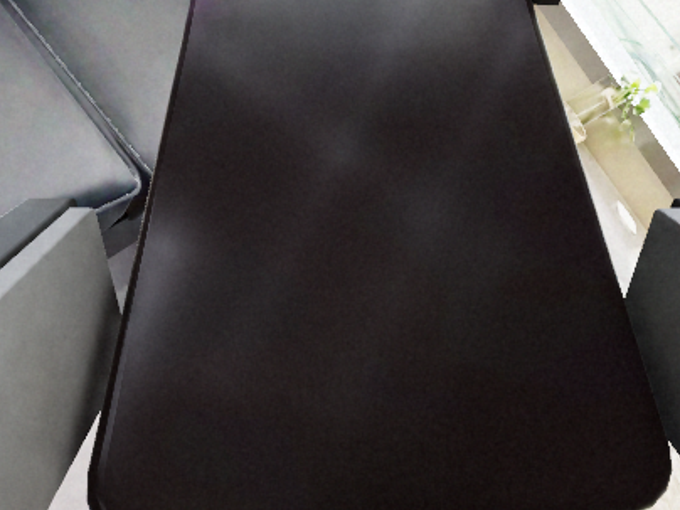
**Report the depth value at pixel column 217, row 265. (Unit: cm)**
The camera is 7.3 cm from pixel column 217, row 265.

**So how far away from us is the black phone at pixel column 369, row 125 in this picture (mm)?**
I'd estimate 87 mm.

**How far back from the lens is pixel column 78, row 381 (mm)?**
64 mm from the camera.

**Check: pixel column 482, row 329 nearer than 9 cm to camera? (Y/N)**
Y.

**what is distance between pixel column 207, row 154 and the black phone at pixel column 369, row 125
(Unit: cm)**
The distance is about 2.9 cm.

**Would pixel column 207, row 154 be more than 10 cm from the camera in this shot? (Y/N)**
N.

